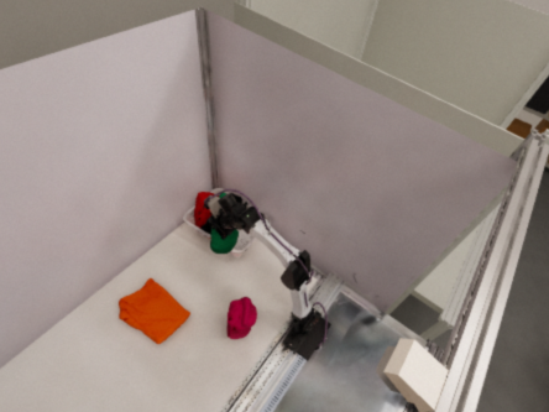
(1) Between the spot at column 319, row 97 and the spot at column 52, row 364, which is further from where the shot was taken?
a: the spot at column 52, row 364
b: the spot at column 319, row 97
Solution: a
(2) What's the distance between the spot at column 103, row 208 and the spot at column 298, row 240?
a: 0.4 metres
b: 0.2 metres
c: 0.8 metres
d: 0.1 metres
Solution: c
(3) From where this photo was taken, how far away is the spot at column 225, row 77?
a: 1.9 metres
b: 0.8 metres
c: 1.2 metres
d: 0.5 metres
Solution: c
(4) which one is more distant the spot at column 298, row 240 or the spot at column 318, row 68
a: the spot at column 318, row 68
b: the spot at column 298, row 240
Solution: b
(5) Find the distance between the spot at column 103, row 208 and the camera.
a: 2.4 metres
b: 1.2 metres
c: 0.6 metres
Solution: b
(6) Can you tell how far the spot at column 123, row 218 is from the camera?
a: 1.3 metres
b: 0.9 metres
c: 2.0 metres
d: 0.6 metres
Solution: a
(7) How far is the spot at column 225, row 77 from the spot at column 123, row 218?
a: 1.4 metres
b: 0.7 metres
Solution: b
